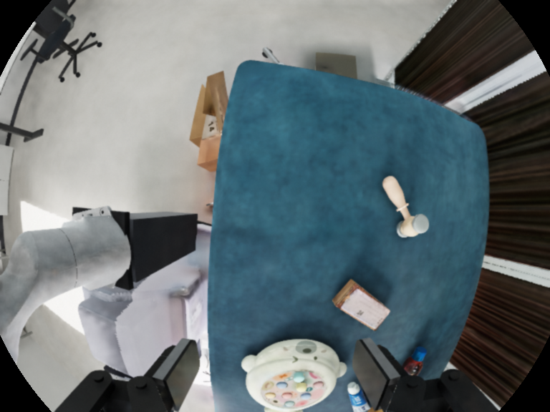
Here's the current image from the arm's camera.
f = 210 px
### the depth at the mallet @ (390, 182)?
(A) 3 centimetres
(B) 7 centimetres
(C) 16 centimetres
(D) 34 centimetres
D

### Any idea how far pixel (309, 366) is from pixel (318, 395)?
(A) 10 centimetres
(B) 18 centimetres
A

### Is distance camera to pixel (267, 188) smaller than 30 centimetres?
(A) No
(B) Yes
A

